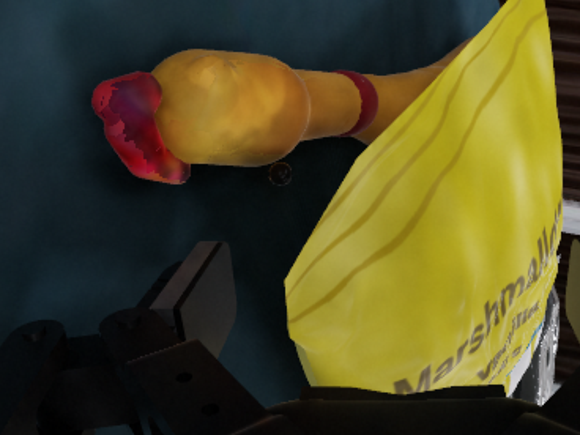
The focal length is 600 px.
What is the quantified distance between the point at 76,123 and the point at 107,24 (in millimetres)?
24

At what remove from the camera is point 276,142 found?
14.7 cm

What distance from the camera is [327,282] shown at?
5.72 inches

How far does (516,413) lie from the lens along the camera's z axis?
0.251ft

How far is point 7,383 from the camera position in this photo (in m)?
0.092

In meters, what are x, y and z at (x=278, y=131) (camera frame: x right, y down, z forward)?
(-0.003, -0.021, 0.145)

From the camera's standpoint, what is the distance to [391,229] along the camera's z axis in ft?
0.520

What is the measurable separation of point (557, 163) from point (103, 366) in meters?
0.196

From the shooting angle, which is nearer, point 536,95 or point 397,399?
point 397,399

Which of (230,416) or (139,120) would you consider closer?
(230,416)

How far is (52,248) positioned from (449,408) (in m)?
0.092

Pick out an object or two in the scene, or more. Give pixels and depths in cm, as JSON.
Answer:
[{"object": "yellow rubber chicken", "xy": [245, 112], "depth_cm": 13.3}, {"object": "yellow marshmallow bag", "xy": [465, 216], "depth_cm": 18.1}]

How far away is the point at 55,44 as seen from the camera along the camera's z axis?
11.9cm

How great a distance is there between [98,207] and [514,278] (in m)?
0.143

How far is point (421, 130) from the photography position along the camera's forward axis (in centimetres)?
16.5

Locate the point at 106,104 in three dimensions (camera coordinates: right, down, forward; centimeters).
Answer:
(-3.7, -2.2, 11.6)

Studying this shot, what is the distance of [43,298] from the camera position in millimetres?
127
